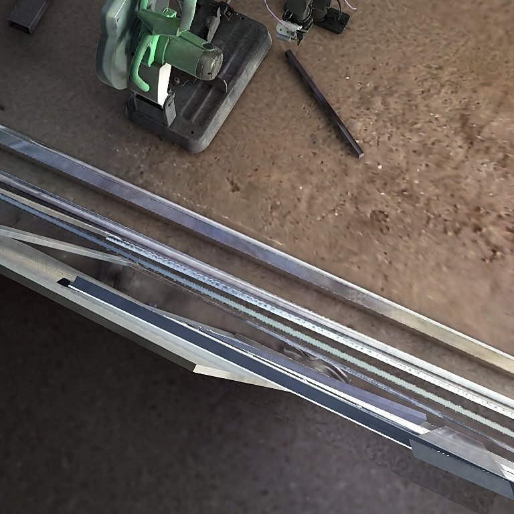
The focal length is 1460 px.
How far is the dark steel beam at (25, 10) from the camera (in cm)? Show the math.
Real span ≈ 8.1 cm
Opposite edges: (16, 4), (40, 19)
Apparent span = √((40 - 16)² + (19 - 4)²) = 28 px
Depth = focal length · real span / apparent span = 1460 · 8.1 / 28 = 422.4 cm
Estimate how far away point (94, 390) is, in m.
4.00
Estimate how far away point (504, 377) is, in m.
4.02
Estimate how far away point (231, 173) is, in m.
4.26
